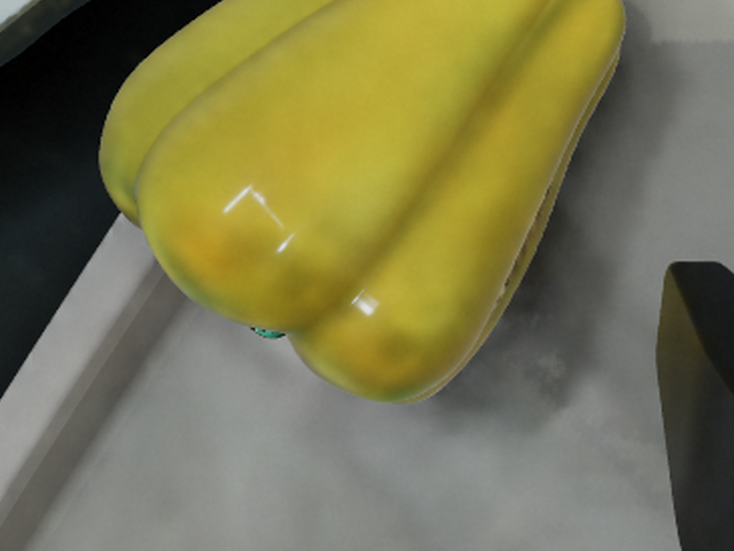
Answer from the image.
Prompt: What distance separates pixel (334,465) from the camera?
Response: ~16.8 cm

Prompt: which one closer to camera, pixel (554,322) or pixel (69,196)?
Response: pixel (554,322)

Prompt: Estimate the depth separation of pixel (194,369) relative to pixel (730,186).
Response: ~2.9 cm

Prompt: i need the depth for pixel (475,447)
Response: ~16.1 cm

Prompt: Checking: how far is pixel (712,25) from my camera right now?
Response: ~14.2 cm

